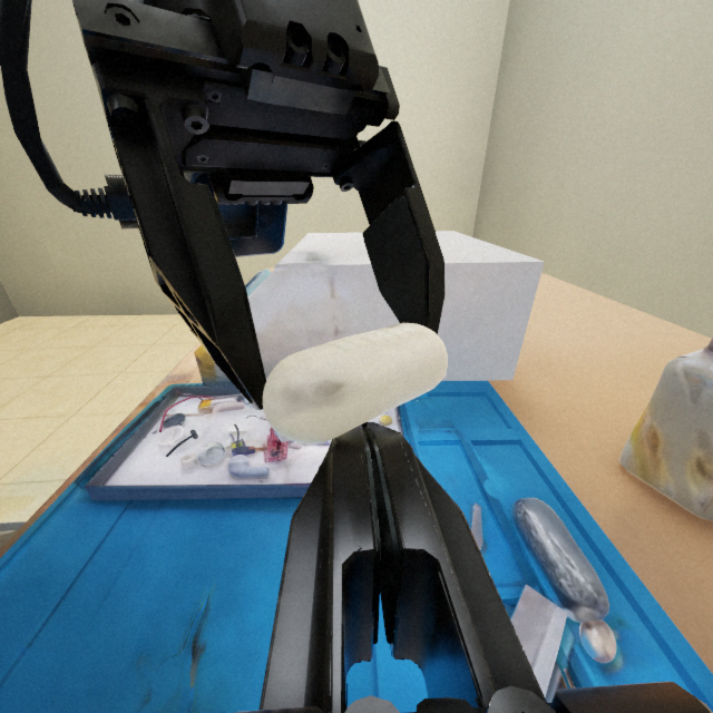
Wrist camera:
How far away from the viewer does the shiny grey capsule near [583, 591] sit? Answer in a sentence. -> Relative to the camera, the shiny grey capsule near [583, 591] sits at a depth of 124 millimetres.
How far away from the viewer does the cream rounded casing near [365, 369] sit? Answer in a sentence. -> Relative to the camera, the cream rounded casing near [365, 369] sits at a depth of 75 millimetres.
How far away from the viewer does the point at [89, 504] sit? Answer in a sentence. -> Relative to the camera, the point at [89, 504] sits at a depth of 177 millimetres.
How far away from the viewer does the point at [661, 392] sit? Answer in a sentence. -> Relative to the camera, the point at [661, 392] sits at a depth of 177 millimetres.
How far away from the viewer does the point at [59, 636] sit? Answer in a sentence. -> Relative to the camera, the point at [59, 636] sits at a depth of 125 millimetres.
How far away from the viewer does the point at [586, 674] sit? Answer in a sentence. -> Relative to the camera, the point at [586, 674] sits at a depth of 112 millimetres.
